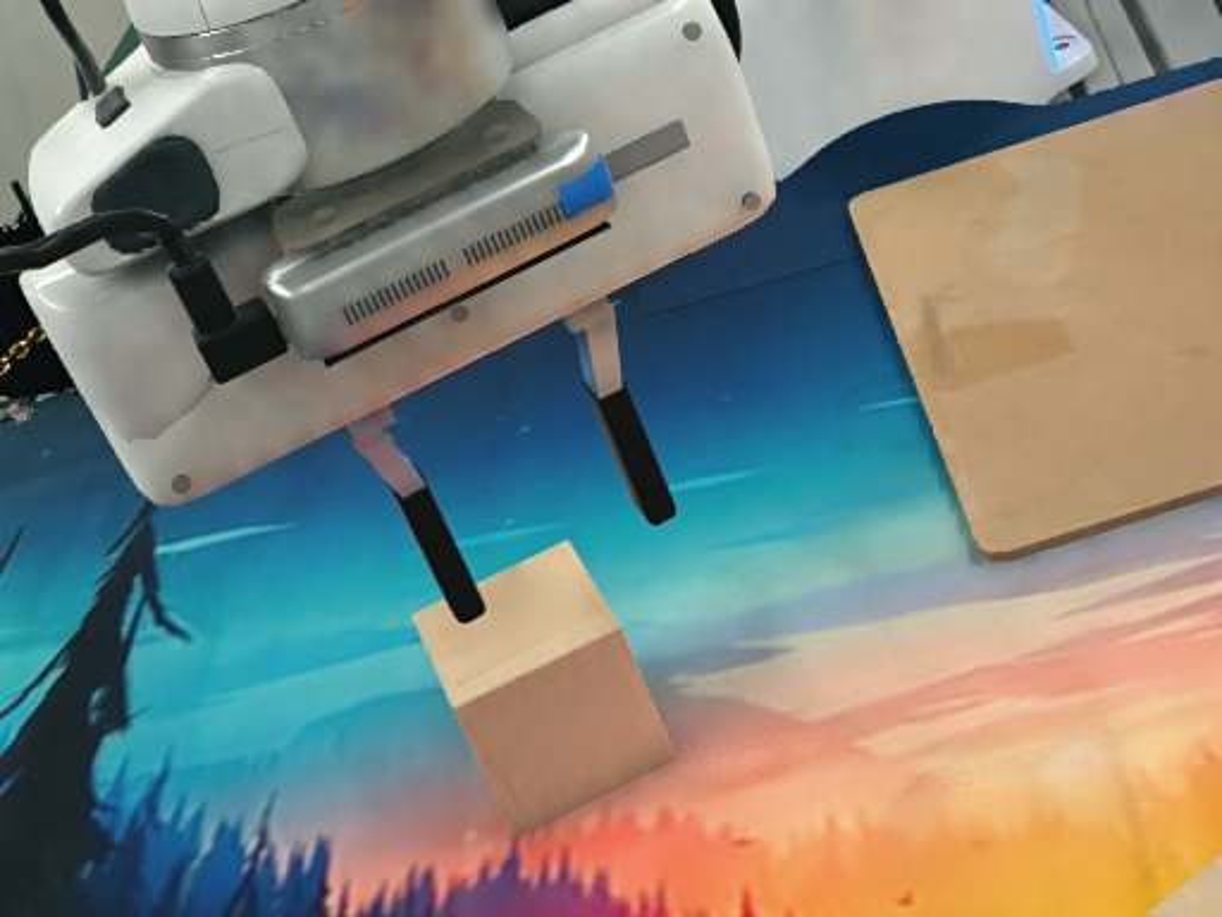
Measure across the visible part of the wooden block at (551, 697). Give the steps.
Actual size ~ 8.1 cm
Edge pixels: (491, 578), (601, 797)
Size in the image = sqrt((601 - 491)**2 + (797 - 578)**2) = 245 px
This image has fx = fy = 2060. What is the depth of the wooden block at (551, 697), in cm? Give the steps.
Depth = focal length * actual size / size in the image = 2060 * 8.1 / 245 = 68.1 cm
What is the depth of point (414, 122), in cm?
51.1
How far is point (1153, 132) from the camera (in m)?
0.90
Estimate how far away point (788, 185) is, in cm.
98.1
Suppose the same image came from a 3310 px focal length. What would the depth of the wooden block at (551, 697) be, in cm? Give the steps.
Depth = focal length * actual size / size in the image = 3310 * 8.1 / 245 = 109.4 cm
